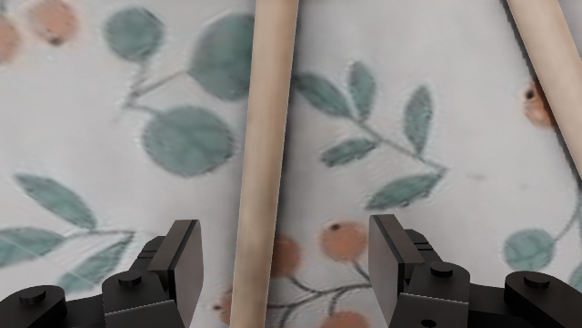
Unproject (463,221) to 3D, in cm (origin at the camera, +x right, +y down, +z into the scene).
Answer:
(7.4, 2.5, 22.2)

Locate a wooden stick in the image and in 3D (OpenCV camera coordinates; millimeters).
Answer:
[279, 46], at (-4, -43, 187)

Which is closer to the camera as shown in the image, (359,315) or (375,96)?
(375,96)

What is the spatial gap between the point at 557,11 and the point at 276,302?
16.2 cm

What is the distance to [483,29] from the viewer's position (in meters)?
0.20

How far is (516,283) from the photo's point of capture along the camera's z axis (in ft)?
0.35

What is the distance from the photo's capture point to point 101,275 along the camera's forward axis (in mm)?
226

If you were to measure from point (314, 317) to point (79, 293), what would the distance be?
0.344 feet

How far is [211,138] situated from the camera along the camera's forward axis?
0.692 feet

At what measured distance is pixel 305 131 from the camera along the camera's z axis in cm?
21.1

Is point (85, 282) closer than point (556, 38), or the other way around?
point (556, 38)

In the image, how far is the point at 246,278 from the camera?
210 mm

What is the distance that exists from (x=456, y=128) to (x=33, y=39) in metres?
0.17

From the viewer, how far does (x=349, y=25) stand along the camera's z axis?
0.20 metres

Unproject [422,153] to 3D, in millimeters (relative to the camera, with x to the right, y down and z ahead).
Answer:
(55, -4, 214)

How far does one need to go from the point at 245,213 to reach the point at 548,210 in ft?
0.43

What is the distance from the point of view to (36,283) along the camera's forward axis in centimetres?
22.6
